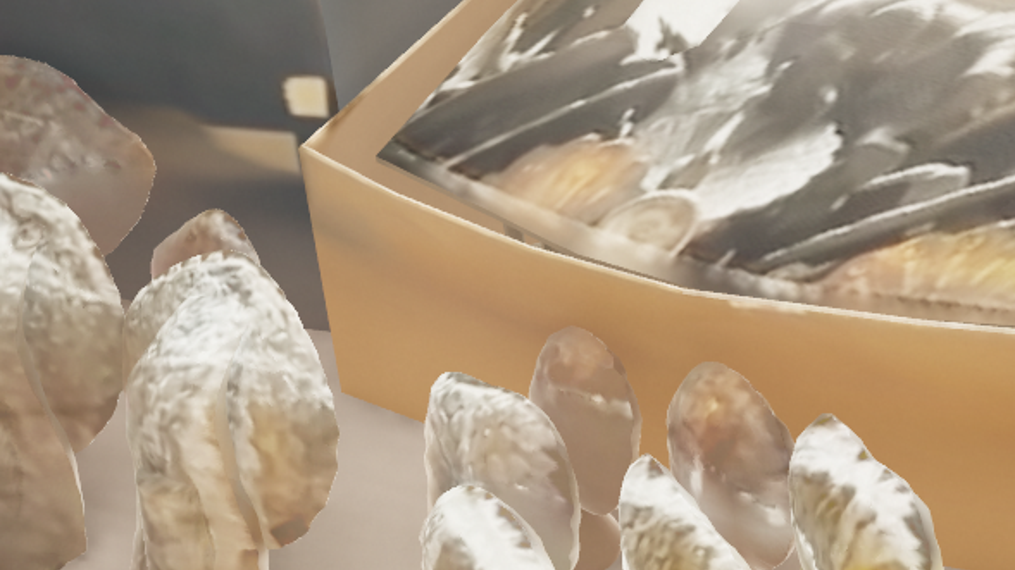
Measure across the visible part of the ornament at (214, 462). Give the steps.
Actual span: about 8.4 cm
Endpoints: (133, 461), (337, 466)
Apparent span = sqrt((337 - 133)^2 + (466 - 461)^2) = 204 px
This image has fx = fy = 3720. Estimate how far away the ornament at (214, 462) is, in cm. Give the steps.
Depth = focal length * actual span / apparent span = 3720 * 8.4 / 204 = 153.2 cm
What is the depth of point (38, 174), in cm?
160.0
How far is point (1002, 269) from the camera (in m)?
1.471
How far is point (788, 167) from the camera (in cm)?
152.1
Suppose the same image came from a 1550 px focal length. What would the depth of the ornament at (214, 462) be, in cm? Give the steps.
Depth = focal length * actual span / apparent span = 1550 * 8.4 / 204 = 63.8 cm
